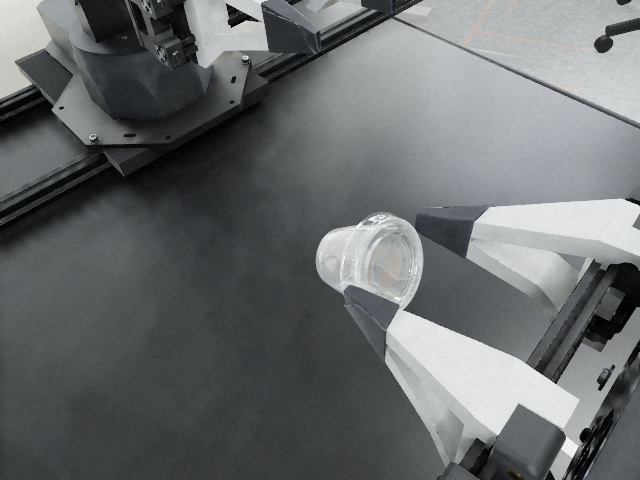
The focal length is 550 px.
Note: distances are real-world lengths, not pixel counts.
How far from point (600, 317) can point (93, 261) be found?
407 millimetres

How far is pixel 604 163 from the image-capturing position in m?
0.511

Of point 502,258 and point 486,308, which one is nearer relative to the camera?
point 502,258

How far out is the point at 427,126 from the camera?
567mm

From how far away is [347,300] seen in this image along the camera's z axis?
22.0 cm

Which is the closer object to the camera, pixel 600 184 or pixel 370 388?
pixel 370 388

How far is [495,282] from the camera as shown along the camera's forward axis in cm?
43.5

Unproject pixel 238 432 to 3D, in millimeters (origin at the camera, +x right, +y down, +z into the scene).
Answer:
(-55, 130, 372)

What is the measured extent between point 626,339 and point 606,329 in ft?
0.667

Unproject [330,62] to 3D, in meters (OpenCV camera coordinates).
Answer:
(0.013, -0.212, 0.659)

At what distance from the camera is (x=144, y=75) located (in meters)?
0.520

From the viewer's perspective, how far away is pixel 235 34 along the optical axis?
0.295m

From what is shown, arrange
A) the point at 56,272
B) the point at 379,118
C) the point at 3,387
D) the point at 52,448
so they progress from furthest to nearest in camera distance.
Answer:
1. the point at 379,118
2. the point at 56,272
3. the point at 3,387
4. the point at 52,448

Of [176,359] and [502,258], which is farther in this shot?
[176,359]

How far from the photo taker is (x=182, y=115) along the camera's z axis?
1.821 feet

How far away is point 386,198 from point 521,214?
0.950 feet

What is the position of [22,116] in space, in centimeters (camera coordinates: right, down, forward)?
(-34.4, -14.3, 63.7)

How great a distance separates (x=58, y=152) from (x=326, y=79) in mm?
305

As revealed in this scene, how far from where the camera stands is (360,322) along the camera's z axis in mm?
215

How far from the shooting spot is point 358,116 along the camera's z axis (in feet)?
1.925

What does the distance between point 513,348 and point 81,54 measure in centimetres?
46.1

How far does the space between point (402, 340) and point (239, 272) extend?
0.955 feet

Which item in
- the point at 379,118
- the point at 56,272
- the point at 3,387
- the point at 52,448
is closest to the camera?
the point at 52,448
